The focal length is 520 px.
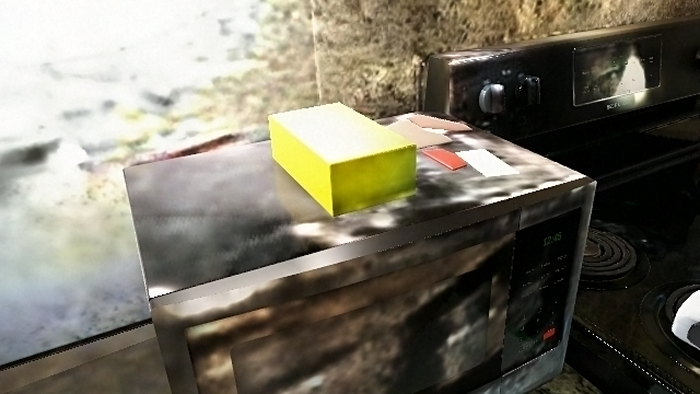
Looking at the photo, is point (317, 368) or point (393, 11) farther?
point (393, 11)

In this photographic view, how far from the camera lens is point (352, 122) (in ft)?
1.86

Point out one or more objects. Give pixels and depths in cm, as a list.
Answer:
- white flat rectangle (480, 160): 59.0 cm
- stove burner coil (594, 264): 78.5 cm
- stove knob (492, 94): 81.9 cm
- red slab (446, 159): 59.3 cm
- yellow box (346, 169): 47.3 cm

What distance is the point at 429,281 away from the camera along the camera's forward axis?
1.563 feet

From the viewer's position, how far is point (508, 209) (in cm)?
48.8

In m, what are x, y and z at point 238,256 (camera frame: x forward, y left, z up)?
(0.435, 0.092, -0.049)

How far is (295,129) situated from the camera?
1.813ft

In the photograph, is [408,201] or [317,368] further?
[408,201]

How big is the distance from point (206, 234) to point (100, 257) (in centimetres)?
36.3

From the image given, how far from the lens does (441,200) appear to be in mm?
510

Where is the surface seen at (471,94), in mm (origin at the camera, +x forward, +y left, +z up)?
(824, -192, 161)

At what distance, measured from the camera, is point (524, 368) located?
23.62 inches

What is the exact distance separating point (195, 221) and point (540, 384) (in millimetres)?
452

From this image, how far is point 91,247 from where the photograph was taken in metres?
0.74

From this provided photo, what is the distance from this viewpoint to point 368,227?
47.0 cm

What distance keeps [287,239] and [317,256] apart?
1.62 inches

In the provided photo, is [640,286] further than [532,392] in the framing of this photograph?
Yes

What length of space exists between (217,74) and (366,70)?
0.784 feet
